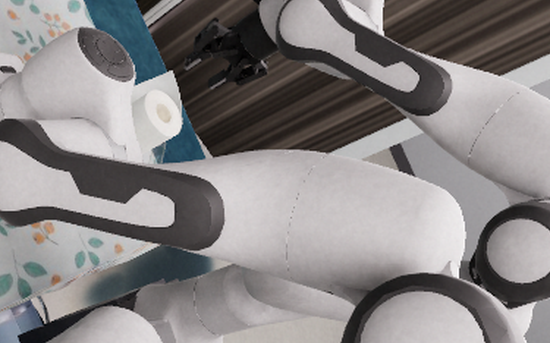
Q1. how far away is the spot at pixel (399,69) from the camera in this shot
A1. 80.7 centimeters

Q2. Let me check the distance from the spot at pixel (502,318) to the spot at pixel (72,207).
A2. 33.4 centimeters

Q3. Is it the case that the spot at pixel (465,37) lies farther from the camera than the spot at pixel (16,22)? Write 1 for yes and 0 for no.
A3. 1

Q4. Can you tell how far the spot at pixel (502,318) is from the camera?
A4. 37.3 centimeters

Q5. what is distance of the spot at pixel (72,207) to the camera
A5. 51.9 centimeters

